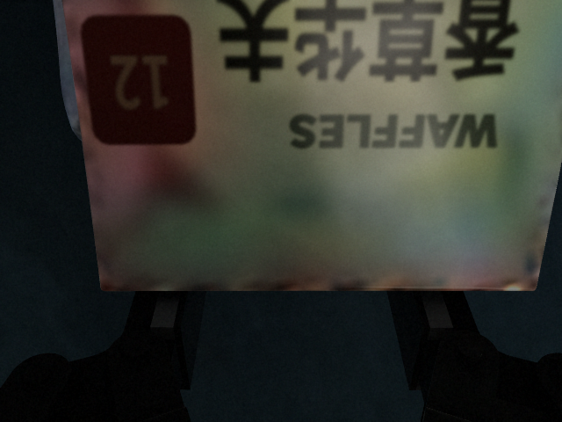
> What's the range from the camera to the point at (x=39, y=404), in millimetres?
The point at (x=39, y=404) sits about 107 millimetres away.
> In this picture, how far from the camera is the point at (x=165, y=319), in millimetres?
Its depth is about 125 millimetres.
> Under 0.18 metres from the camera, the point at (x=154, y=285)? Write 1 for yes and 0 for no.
1
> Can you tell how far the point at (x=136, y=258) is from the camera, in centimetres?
Its depth is about 12.2 centimetres.
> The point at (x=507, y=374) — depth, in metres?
The camera is 0.118 metres from the point at (x=507, y=374).
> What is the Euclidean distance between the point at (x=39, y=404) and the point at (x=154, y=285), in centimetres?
Best guess: 3.2 centimetres.
